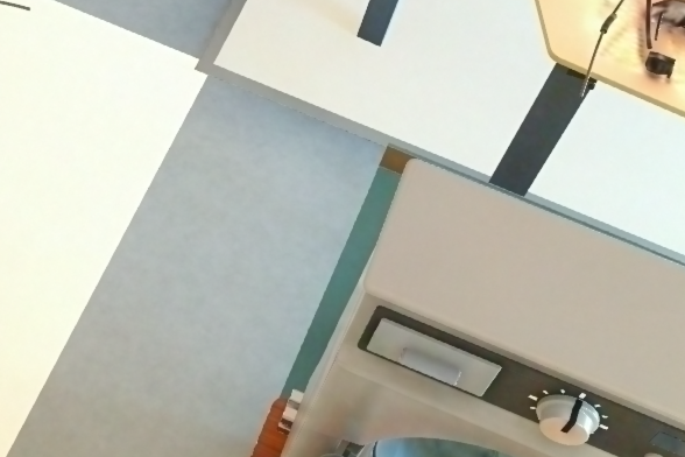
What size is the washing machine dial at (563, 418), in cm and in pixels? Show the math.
Physical size: about 4.9 cm
Opposite edges: (536, 412), (597, 427)
Apparent size = sqrt((597 - 536)^2 + (427 - 412)^2) = 63 px
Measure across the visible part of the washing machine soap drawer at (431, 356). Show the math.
Physical size: about 10.2 cm
Opposite edges: (374, 333), (491, 381)
Apparent size = sqrt((491 - 374)^2 + (381 - 333)^2) = 126 px
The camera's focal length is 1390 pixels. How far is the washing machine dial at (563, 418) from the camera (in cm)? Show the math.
Distance = focal length * physical size / apparent size = 1390 * 4.9 / 63 = 108.1 cm
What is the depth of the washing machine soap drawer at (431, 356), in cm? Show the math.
Distance = focal length * physical size / apparent size = 1390 * 10.2 / 126 = 112.5 cm
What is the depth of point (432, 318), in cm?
109.2
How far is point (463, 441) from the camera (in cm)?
118.6
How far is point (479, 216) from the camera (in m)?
1.151
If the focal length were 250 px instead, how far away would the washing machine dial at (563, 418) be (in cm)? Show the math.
Distance = focal length * physical size / apparent size = 250 * 4.9 / 63 = 19.4 cm
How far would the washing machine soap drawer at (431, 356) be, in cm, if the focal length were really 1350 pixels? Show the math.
Distance = focal length * physical size / apparent size = 1350 * 10.2 / 126 = 109.3 cm
